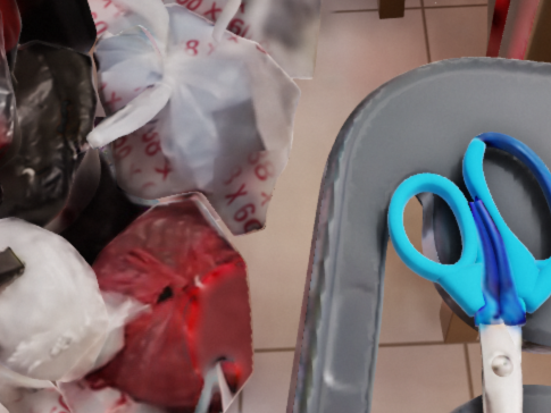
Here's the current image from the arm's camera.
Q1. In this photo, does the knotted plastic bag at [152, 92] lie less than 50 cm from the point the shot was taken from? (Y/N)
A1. N

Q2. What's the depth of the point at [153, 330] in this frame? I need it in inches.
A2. about 42.7 in

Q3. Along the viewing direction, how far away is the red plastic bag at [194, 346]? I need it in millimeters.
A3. about 1088 mm

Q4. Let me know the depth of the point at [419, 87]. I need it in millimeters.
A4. about 354 mm

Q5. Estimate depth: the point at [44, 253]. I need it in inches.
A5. about 40.0 in

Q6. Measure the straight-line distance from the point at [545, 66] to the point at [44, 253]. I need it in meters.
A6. about 0.796 m

